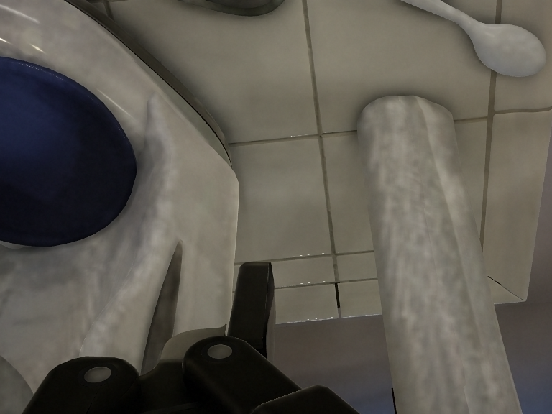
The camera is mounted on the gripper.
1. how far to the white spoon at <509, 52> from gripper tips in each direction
Right by 3.8 inches; up by 0.8 inches; forward by 10.6 inches
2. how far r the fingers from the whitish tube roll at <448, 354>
~5.5 inches
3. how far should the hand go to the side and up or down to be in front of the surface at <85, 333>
Left by 5.5 inches; down by 4.5 inches
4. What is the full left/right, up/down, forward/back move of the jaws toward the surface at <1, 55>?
Left by 7.1 inches; up by 1.0 inches; forward by 8.7 inches
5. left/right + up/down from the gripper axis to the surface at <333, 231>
Left by 0.1 inches; down by 4.6 inches
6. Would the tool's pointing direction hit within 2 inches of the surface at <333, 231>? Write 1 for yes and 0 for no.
0
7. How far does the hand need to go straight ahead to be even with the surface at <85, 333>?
~7.2 inches
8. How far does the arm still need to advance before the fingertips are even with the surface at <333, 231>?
~13.3 inches
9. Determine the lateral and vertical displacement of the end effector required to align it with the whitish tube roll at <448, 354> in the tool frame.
Right by 1.3 inches; down by 3.3 inches
